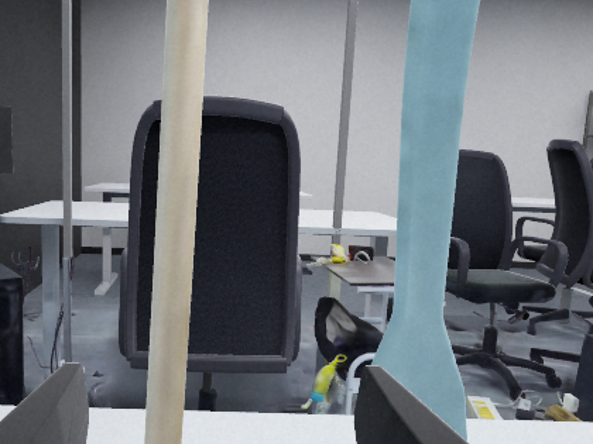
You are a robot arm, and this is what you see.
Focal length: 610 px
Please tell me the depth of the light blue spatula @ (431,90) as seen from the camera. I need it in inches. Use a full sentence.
Relative to the camera, the light blue spatula @ (431,90) sits at a depth of 8.2 in.
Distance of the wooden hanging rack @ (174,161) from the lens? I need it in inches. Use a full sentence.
Seen from the camera, the wooden hanging rack @ (174,161) lies at a depth of 9.0 in.
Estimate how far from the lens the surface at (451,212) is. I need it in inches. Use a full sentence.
The range from the camera to the surface at (451,212) is 8.4 in.
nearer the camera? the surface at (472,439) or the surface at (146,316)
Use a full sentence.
In the comparison between the surface at (472,439) and the surface at (146,316), the closer to the camera is the surface at (472,439).
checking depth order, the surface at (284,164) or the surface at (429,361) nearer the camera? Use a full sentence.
Between the surface at (284,164) and the surface at (429,361), the one more in the foreground is the surface at (429,361).
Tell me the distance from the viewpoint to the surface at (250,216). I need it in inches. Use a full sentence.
The surface at (250,216) appears at a camera distance of 62.7 in.
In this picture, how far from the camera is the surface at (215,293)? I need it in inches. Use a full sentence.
Along the camera's viewing axis, the surface at (215,293) is 63.4 in out.
